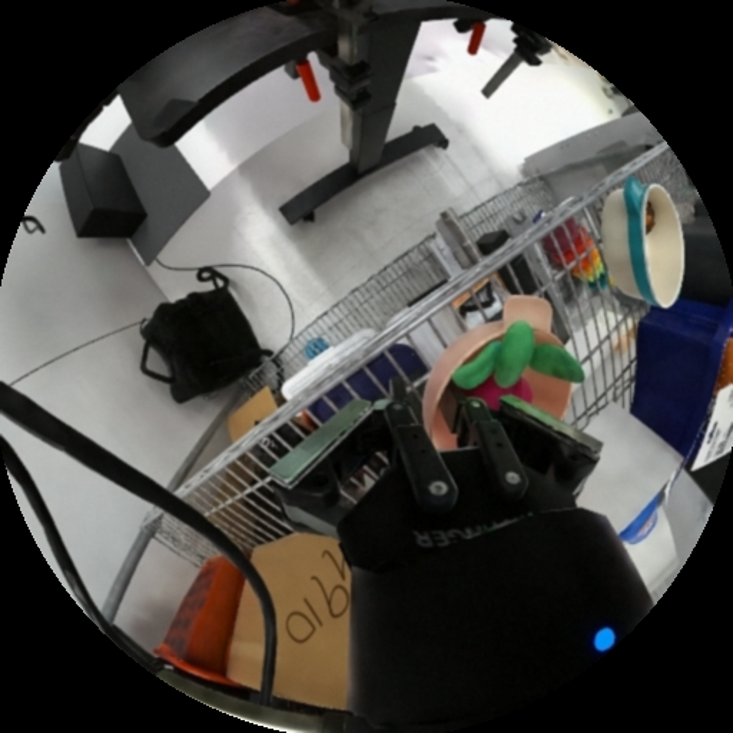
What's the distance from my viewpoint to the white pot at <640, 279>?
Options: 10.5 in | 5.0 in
5.0 in

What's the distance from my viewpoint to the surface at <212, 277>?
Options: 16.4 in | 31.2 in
31.2 in

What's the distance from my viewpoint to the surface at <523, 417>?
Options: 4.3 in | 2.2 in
4.3 in

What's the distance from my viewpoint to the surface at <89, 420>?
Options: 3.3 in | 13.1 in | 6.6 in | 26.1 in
13.1 in

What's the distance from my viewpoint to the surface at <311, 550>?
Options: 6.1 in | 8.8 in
8.8 in

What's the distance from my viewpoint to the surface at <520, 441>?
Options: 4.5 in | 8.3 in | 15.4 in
4.5 in

